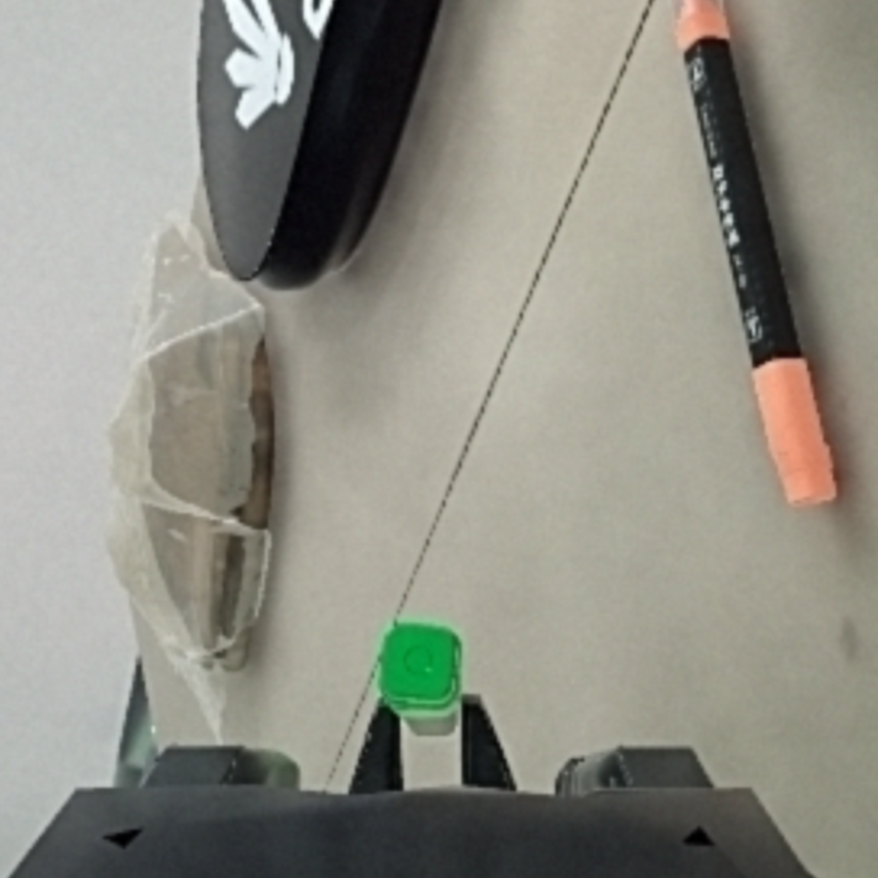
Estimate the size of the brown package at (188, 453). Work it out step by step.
True size ≈ 29.0 cm
Opposite edges: (179, 674), (199, 229)
Apparent size = √((199 - 179)² + (674 - 229)²) = 445 px
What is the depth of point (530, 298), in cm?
39.8
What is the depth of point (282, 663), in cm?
63.9
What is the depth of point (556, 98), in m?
0.383
